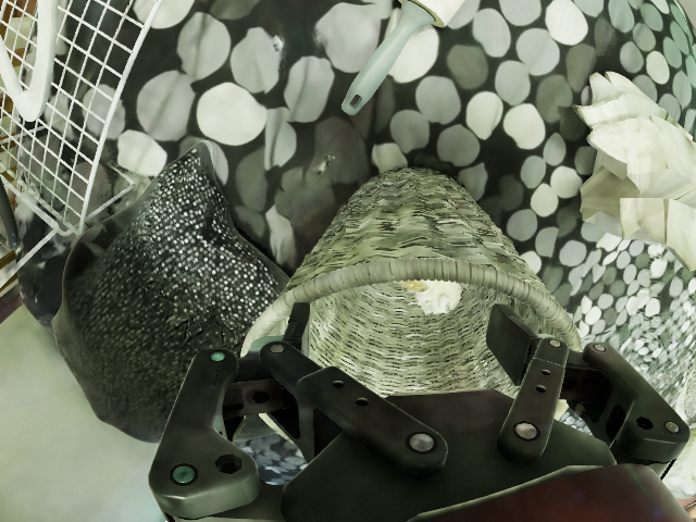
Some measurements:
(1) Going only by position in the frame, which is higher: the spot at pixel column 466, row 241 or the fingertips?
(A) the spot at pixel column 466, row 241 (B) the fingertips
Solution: A
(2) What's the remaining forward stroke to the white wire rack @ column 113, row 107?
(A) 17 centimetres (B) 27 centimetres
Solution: A
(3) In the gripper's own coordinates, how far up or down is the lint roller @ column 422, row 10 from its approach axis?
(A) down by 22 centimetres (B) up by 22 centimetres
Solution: B
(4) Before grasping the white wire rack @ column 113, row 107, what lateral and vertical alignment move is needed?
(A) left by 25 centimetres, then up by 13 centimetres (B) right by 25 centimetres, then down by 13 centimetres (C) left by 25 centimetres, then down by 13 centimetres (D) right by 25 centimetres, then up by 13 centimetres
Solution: A
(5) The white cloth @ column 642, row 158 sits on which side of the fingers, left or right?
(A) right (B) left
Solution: A
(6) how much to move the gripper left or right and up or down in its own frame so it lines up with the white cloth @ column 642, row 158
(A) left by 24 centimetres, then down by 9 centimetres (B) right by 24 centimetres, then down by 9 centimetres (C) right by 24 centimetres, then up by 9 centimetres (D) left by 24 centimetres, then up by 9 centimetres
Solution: C
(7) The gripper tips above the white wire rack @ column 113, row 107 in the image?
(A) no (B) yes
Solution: A
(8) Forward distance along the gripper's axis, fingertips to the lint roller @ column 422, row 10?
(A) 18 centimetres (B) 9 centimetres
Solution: A
